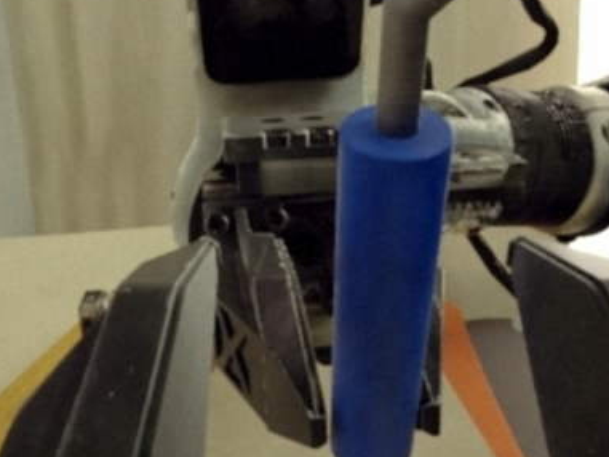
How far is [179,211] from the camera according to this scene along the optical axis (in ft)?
0.696

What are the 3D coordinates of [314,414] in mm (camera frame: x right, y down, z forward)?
(1, 27, 110)

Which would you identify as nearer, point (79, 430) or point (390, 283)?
point (79, 430)

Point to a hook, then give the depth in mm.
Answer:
(386, 280), 90 mm

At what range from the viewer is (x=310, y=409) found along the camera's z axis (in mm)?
111

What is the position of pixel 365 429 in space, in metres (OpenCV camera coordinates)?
(0.009, 0.028, 0.107)

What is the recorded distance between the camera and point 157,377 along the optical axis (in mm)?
68

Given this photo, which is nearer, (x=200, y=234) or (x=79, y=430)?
(x=79, y=430)

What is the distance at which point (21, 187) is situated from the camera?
1871mm

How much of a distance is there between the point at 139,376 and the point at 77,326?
369 mm

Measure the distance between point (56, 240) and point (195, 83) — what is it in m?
0.458

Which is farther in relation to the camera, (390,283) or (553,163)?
(553,163)

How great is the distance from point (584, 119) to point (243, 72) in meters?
0.174

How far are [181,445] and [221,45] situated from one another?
0.411 feet

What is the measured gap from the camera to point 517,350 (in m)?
1.942

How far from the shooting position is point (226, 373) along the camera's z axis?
0.470ft

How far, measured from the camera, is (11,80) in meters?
1.785

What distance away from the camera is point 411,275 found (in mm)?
90
